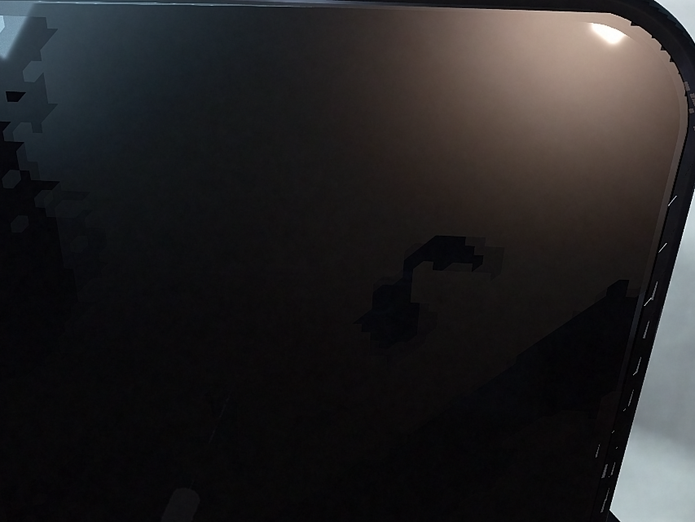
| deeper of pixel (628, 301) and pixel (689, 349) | pixel (689, 349) |
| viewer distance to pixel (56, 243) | 3.1 inches |
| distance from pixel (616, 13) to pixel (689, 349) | 6.6 inches |
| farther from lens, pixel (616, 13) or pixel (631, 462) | pixel (631, 462) |
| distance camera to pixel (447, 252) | 3.1 inches |
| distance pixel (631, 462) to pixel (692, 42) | 7.5 inches |
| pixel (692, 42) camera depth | 2.7 inches |
